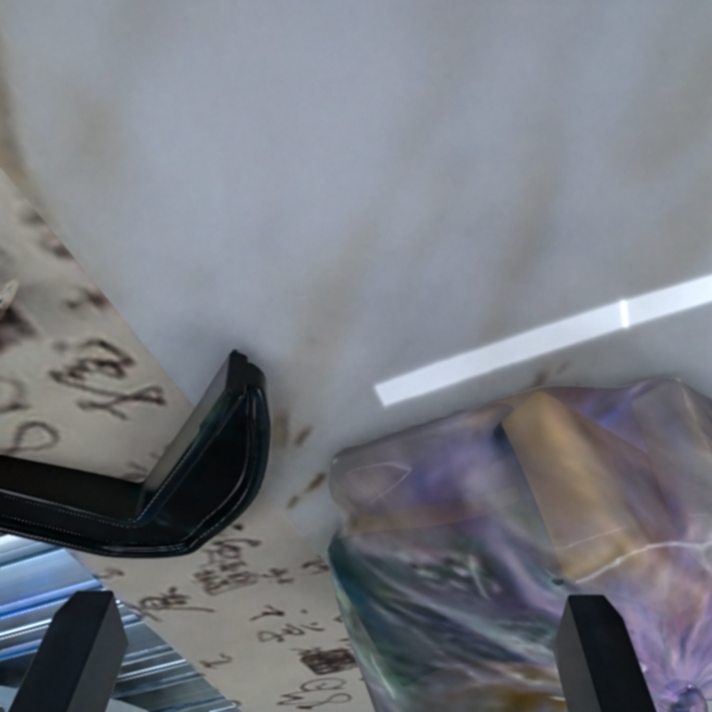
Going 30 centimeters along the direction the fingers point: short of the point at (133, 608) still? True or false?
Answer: False.
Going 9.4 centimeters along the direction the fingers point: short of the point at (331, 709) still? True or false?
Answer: True.
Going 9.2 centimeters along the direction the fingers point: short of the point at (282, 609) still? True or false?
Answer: True.
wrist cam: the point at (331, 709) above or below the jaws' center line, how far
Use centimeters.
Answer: 34.7 down
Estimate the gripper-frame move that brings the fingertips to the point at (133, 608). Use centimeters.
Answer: 11.7 left, 18.3 down, 14.6 forward
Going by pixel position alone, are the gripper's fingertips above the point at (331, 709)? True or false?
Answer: True.
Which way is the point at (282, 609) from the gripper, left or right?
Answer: left
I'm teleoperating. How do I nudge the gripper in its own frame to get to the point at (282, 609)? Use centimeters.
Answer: 4.0 left, 20.1 down, 15.9 forward
